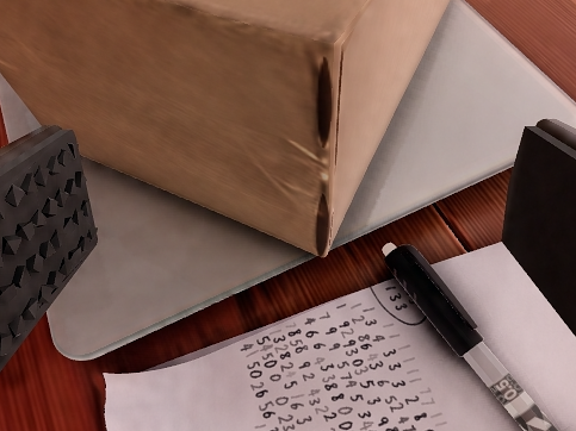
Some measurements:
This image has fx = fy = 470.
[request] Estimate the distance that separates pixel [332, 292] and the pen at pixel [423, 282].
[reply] 1.6 inches
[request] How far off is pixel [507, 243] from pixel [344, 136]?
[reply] 2.2 inches
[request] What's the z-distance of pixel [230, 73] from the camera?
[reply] 4.5 inches
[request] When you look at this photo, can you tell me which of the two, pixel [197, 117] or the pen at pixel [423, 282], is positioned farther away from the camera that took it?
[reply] the pen at pixel [423, 282]
